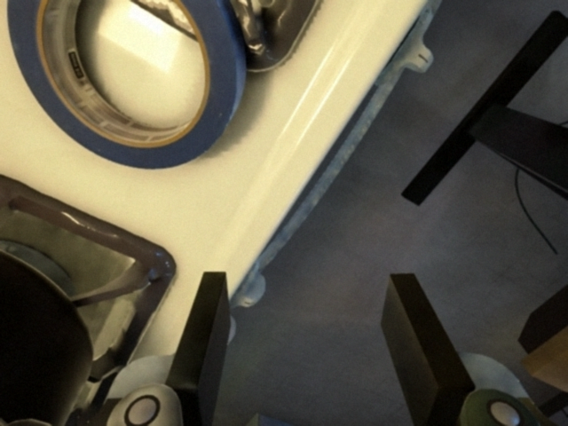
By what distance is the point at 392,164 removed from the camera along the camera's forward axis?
1.181 m

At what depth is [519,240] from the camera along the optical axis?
133.5 centimetres

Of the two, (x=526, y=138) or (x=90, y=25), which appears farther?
(x=526, y=138)

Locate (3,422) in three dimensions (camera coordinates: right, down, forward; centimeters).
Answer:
(-13.9, 10.4, 16.7)

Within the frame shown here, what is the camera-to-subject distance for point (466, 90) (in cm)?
106.2

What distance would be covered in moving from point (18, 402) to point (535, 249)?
5.423 ft

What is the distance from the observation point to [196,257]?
250mm

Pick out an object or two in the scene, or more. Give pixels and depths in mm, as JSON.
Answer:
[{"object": "blue tape", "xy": [59, 90], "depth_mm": 167}, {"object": "burner grate", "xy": [21, 197], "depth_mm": 218}]

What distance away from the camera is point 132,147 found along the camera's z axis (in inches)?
7.15

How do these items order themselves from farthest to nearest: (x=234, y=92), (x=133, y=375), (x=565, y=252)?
(x=565, y=252)
(x=234, y=92)
(x=133, y=375)

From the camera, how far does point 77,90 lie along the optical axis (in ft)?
0.586

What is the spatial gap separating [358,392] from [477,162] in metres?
1.328

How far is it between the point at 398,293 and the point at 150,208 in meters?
0.187

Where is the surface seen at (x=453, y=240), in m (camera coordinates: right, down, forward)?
(0.675, 0.111, 1.336)

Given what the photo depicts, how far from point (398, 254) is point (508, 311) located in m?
0.633

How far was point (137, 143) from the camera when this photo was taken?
0.591ft

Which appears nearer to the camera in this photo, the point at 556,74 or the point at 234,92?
the point at 234,92

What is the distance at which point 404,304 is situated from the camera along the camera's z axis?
0.087 meters
